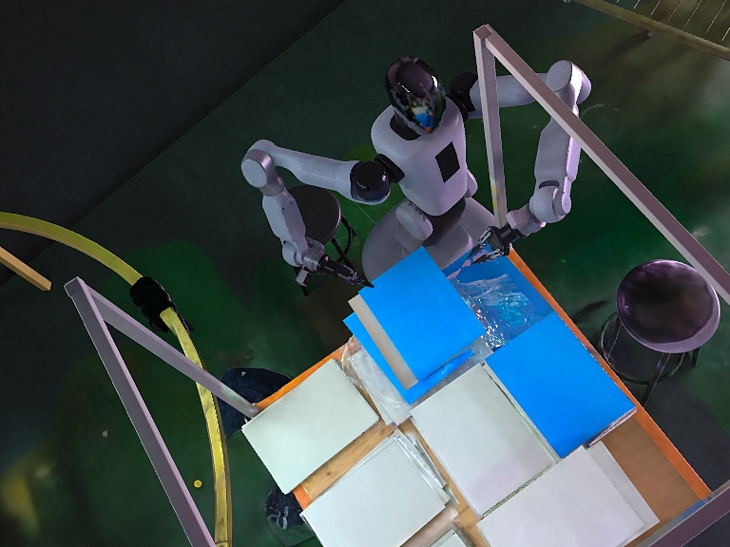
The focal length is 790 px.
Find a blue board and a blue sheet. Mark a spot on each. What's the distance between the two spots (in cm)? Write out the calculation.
Blue board: at (547, 386), depth ≈ 223.6 cm
Blue sheet: at (428, 338), depth ≈ 238.7 cm
Difference in the image plane ≈ 36.1 cm
Depth difference = 238.7 − 223.6 = 15.1 cm
Straight-line distance = √(difference in the image plane² + depth difference²) = √(36.1² + 15.1²) = 39.1 cm
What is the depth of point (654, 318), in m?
2.517
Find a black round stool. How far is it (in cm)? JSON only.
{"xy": [684, 317], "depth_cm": 250.5}
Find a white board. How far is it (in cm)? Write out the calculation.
Pixel: (306, 439)
Edges: (263, 462), (355, 389)
Apparent span = √((355 − 263)² + (462 − 389)²) = 117 px
Actual span ≈ 35.3 cm
Distance = focal length × actual span / apparent span = 790 × 35.3 / 117 = 238.4 cm
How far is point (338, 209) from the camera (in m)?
3.090
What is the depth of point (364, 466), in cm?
234.2
